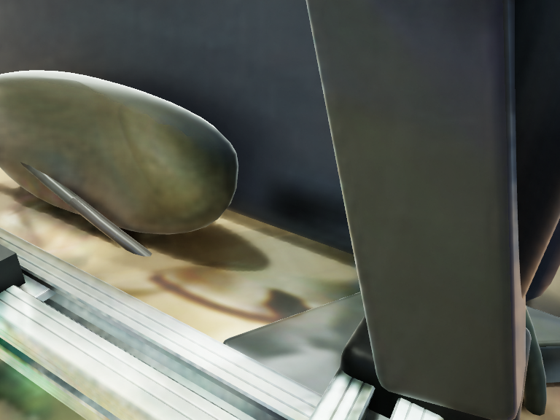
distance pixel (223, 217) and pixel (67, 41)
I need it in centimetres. A straight line from pixel (223, 217) to pixel (67, 41) would be 16.1 cm long.
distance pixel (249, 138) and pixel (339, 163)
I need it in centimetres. A straight line from pixel (249, 138) to pixel (339, 163) would be 14.9 cm long.
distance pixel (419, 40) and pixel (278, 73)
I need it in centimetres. A straight line from pixel (419, 40) to pixel (278, 73) would be 14.6 cm long.
